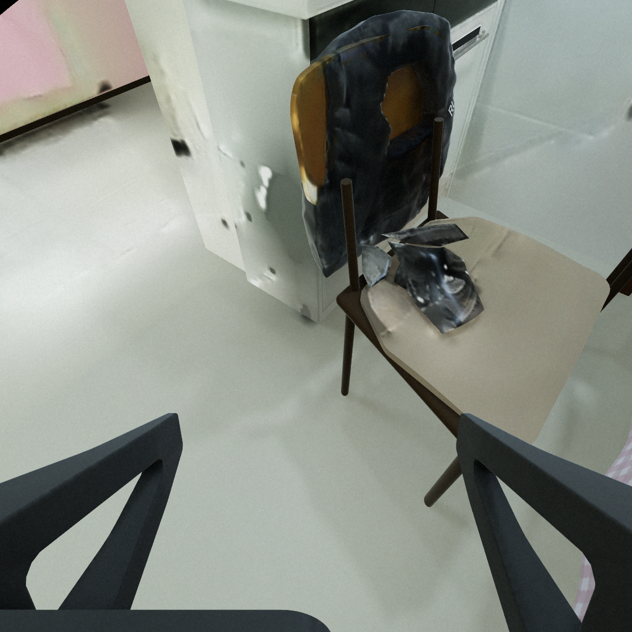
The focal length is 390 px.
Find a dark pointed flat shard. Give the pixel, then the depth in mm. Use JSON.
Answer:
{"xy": [419, 237], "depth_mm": 782}

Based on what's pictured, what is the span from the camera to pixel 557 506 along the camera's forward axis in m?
0.074

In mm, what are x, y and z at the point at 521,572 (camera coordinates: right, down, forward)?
(50, 62, 94)

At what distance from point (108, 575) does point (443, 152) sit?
98.9 cm

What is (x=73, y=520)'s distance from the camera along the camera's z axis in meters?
0.079

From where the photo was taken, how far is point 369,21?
2.241ft

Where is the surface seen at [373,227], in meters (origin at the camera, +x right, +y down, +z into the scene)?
(0.129, -0.197, 0.855)

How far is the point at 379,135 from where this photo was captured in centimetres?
74.8

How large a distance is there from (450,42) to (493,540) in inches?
37.58

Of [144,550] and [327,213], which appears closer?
[144,550]

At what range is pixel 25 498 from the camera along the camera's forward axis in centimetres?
7.0

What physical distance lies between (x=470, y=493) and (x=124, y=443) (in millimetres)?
96

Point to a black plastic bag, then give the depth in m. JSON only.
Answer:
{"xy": [444, 276], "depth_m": 0.733}

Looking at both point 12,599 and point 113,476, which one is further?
point 113,476

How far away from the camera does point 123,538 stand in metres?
0.103

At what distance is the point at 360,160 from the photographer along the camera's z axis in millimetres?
747

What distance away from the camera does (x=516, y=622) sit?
9.0 cm

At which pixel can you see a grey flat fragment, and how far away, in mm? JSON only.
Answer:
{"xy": [375, 273], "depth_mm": 790}

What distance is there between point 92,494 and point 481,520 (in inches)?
3.82

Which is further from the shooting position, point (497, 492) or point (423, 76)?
point (423, 76)
